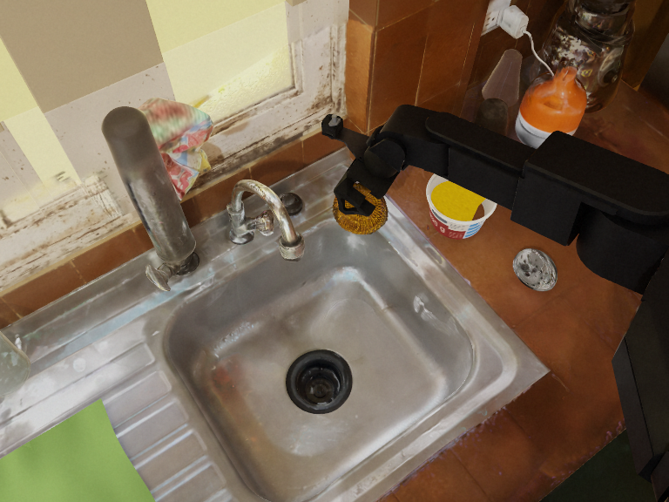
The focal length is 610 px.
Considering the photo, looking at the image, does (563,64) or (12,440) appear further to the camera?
(563,64)

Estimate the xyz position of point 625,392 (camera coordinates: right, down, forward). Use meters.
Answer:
(0.276, 0.135, 0.581)

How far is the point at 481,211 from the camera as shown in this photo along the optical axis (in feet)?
3.387

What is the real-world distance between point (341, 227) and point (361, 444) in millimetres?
359

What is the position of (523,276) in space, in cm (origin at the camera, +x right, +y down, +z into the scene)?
(30.0, 4.1, 96.8)

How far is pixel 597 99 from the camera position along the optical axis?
114.8 centimetres

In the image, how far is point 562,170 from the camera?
691 millimetres

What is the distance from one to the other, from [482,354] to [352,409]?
0.814 feet

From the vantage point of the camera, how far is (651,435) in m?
0.522

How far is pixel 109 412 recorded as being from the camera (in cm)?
87.6

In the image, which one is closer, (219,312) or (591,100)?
(219,312)

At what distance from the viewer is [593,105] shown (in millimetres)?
1156

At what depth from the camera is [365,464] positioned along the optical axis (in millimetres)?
840

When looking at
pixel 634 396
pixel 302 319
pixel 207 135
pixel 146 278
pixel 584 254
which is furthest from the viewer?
pixel 302 319

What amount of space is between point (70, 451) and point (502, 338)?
2.109 ft

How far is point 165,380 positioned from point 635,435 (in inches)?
24.84

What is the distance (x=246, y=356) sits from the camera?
1.082 meters
